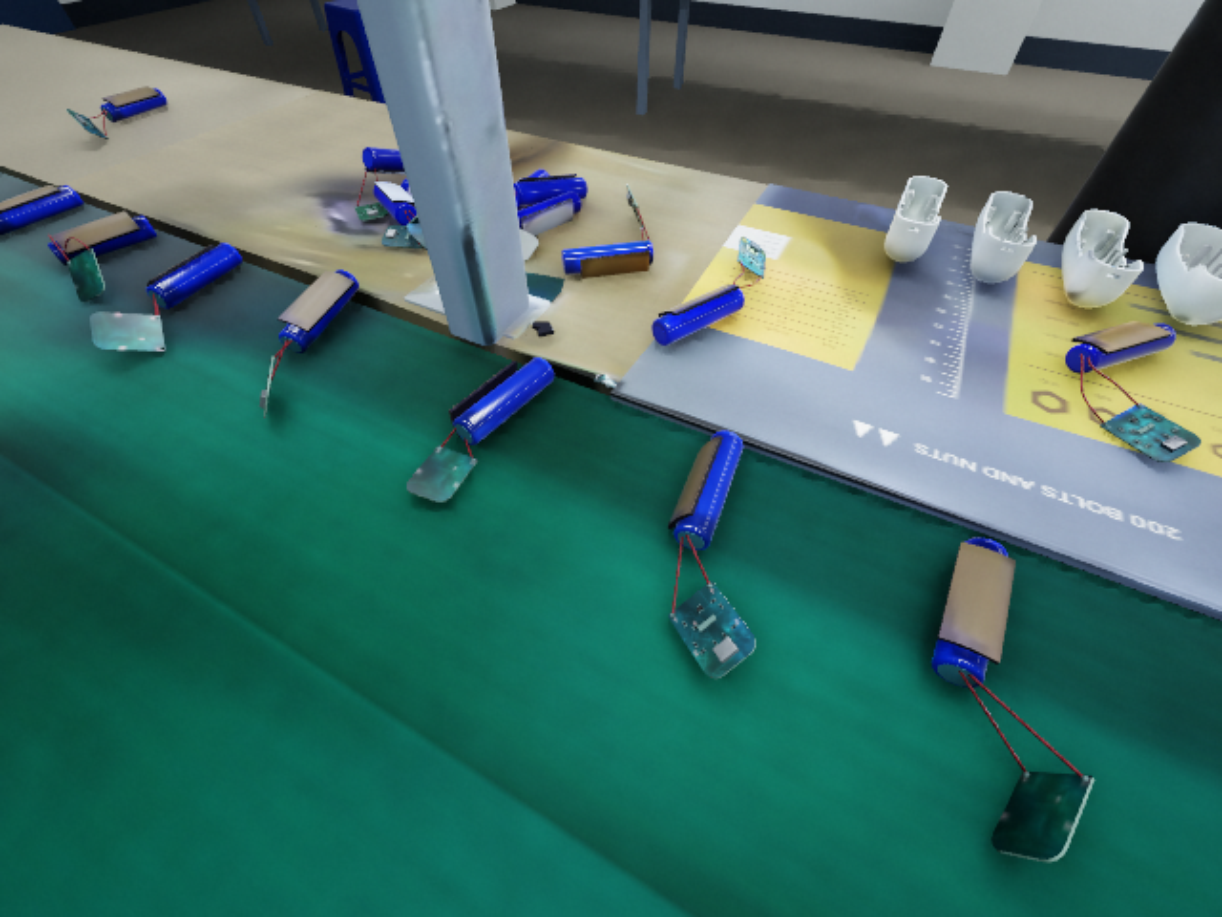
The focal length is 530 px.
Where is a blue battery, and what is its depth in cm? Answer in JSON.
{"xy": [625, 260], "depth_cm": 39.0}
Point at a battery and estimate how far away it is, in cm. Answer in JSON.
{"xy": [14, 211], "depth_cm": 44.9}
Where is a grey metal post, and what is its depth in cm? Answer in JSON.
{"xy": [482, 279], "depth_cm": 31.1}
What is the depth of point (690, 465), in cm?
29.0
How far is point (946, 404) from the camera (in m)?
0.309
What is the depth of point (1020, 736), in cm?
20.4
